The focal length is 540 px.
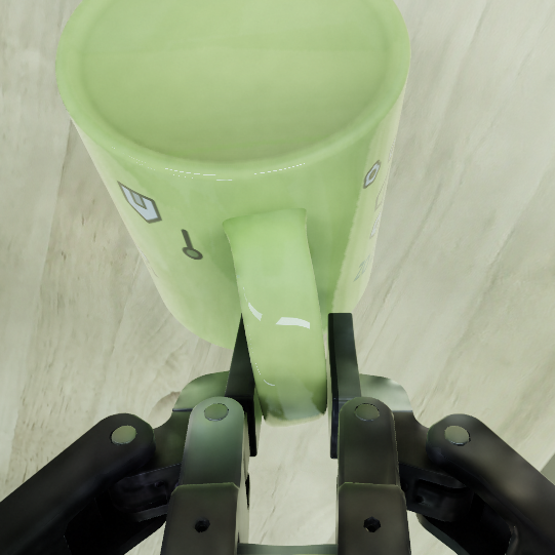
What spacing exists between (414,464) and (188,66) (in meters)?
0.10

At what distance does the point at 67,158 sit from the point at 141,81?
0.20 meters

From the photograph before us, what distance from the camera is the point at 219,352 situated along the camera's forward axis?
0.36 meters

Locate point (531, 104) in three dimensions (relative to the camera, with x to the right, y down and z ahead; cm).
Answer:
(13.5, -9.2, 28.2)

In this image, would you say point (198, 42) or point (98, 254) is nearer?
point (198, 42)

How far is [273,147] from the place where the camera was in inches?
4.59

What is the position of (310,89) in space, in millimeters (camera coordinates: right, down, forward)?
(8, -43, 125)

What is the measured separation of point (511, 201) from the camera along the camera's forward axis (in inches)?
12.02

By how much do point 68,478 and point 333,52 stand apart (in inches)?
4.30

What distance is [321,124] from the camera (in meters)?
0.12

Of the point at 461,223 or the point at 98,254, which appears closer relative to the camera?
the point at 461,223

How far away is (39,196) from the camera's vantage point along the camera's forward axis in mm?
319

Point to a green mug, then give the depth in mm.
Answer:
(233,123), 120 mm

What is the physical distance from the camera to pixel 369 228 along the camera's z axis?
15.8 centimetres

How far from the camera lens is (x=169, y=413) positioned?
38.5 centimetres

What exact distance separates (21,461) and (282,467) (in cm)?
19.4

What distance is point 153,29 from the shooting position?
0.14 metres

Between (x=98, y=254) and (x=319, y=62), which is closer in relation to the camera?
(x=319, y=62)
